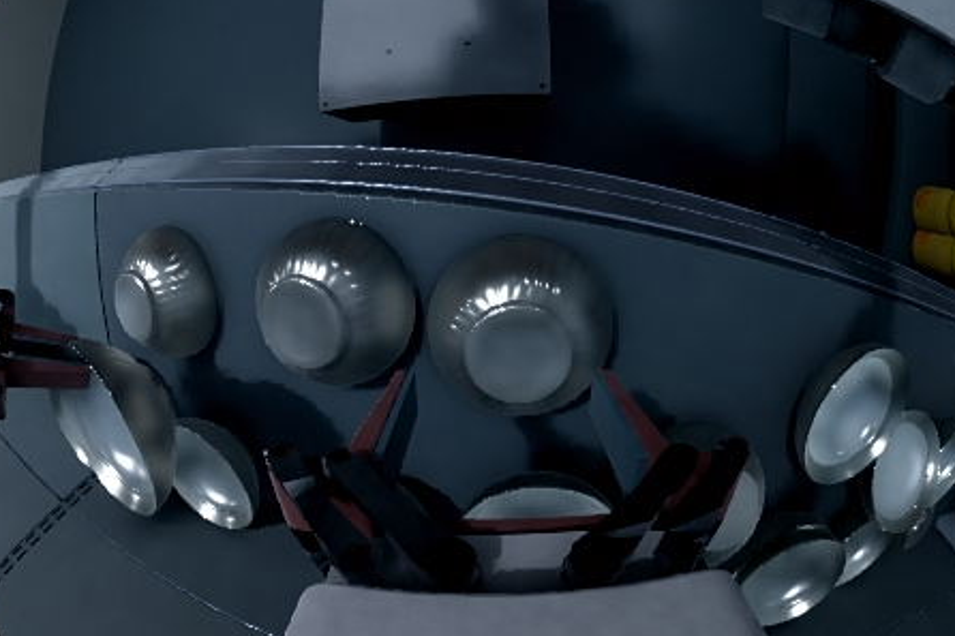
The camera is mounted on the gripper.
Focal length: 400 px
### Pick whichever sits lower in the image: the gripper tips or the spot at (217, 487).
the spot at (217, 487)

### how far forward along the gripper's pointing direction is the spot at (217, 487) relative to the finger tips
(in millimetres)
85 mm

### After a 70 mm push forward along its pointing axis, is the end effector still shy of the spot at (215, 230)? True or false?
true

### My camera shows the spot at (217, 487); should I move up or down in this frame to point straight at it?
down

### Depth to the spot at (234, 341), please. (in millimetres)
284 mm

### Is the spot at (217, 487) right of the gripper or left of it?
left

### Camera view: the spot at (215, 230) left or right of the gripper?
left

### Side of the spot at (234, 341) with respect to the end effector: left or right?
left

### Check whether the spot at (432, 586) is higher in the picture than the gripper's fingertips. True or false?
false

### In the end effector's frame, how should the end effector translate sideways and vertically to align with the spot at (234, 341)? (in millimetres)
left by 214 mm; down by 23 mm

